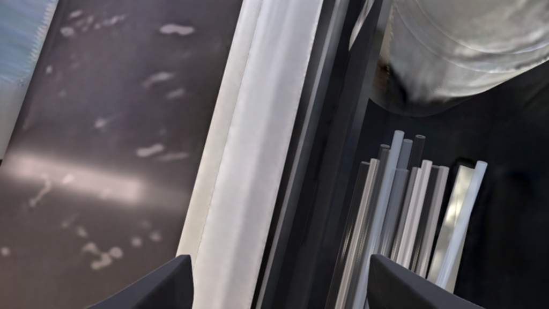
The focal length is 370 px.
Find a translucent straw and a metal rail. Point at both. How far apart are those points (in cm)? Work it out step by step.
Translucent straw: at (383, 206), depth ≈ 23.7 cm
Metal rail: at (282, 83), depth ≈ 23.8 cm
Difference across the image ≈ 10.3 cm
Depth difference = 23.8 − 23.7 = 0.1 cm
Total distance = √(difference across the image² + depth difference²) = √(10.3² + 0.1²) = 10.3 cm
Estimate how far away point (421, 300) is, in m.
0.068
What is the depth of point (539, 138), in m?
0.199
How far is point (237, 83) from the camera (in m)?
0.256
